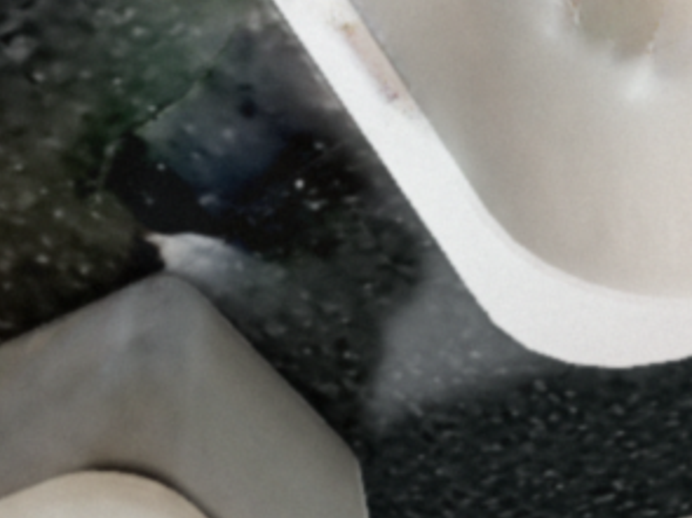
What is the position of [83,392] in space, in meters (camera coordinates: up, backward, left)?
(-0.037, -0.418, 0.073)

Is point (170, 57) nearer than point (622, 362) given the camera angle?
Yes

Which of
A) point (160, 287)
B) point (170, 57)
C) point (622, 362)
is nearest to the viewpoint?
point (170, 57)

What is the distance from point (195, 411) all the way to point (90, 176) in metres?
0.073

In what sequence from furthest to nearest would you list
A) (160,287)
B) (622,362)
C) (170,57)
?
(622,362) → (160,287) → (170,57)

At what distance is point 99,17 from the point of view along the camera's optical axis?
388mm

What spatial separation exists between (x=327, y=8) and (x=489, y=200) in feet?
0.275

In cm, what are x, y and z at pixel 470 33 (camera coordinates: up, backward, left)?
(7.0, -47.2, -3.9)

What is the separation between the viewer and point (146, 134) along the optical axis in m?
0.417

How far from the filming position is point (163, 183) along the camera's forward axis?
43.0 centimetres

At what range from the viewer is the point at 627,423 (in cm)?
50.2

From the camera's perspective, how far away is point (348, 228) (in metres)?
0.441

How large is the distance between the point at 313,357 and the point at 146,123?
10.6 cm

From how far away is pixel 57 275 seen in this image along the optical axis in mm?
457

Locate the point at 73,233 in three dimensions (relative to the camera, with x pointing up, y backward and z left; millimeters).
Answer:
(8, -444, 80)

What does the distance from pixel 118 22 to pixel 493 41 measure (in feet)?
0.489

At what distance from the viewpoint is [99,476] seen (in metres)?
0.364

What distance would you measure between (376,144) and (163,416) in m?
0.094

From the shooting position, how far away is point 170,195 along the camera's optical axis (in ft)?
1.420

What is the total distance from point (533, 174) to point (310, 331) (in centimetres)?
8.4

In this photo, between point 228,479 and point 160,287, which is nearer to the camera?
point 228,479

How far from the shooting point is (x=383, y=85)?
40.1 cm

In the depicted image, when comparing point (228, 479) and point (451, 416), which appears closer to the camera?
point (228, 479)
